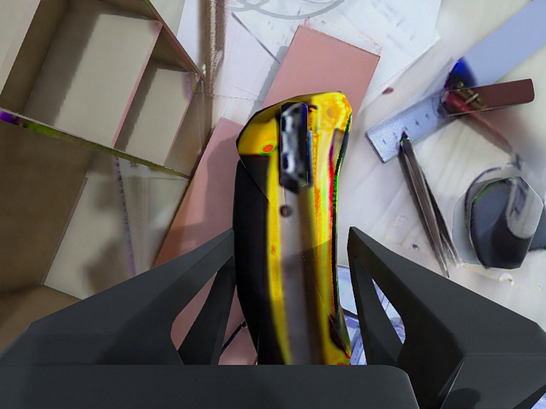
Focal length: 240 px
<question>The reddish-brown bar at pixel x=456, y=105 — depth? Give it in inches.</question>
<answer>I'd estimate 6.6 inches.</answer>
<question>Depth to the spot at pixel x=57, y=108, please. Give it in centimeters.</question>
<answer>It's 15.1 centimeters away.</answer>
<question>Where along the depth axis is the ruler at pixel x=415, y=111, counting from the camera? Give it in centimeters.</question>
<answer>It's roughly 18.1 centimeters from the lens.</answer>
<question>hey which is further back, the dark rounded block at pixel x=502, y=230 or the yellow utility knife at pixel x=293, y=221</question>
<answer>The dark rounded block is the more distant one.</answer>
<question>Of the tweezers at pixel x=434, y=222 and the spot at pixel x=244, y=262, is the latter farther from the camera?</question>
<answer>No.</answer>
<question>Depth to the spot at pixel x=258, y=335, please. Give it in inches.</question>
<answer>The spot at pixel x=258, y=335 sits about 4.2 inches away.</answer>
